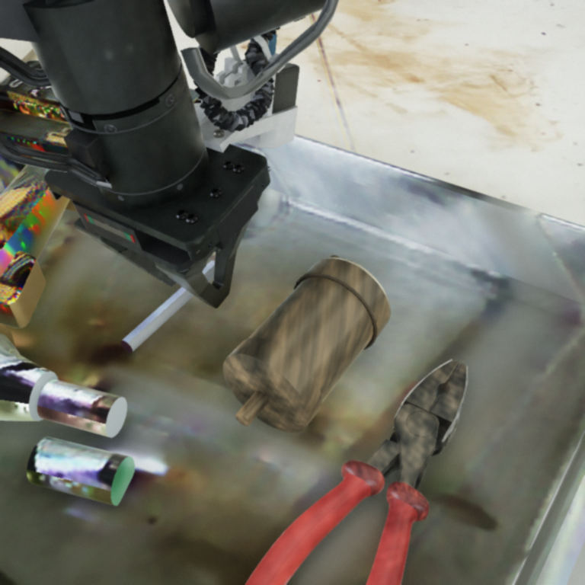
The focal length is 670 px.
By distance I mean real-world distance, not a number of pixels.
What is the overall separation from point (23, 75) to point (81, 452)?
0.170 meters

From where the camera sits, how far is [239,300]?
0.414 meters

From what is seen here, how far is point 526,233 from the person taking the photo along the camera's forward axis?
0.391 metres

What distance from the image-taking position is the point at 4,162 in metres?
0.451

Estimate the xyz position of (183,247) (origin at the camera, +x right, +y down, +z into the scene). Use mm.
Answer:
(-51, -21, 312)

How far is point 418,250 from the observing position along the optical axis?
17.17 inches

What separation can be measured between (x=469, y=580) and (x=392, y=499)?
0.046 metres

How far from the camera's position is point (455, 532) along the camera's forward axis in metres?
0.304

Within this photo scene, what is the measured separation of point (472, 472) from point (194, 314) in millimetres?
183

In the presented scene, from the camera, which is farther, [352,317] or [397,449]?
[352,317]

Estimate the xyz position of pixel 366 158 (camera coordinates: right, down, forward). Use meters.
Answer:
(0.047, -0.086, 0.434)

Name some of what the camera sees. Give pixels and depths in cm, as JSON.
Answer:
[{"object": "motor casing", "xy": [277, 375], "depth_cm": 31.0}, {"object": "red handled pliers", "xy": [436, 419], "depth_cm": 33.1}, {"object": "metal pin", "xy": [136, 340], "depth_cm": 38.2}, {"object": "short silver cylinder", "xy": [94, 482], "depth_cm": 30.9}]

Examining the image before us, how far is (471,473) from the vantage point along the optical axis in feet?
1.066

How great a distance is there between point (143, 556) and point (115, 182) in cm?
17.0

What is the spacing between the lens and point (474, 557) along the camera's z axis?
0.296 metres

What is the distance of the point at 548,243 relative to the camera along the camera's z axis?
387 mm

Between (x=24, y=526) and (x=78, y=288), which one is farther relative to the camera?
(x=78, y=288)

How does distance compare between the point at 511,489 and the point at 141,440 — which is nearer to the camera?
the point at 511,489
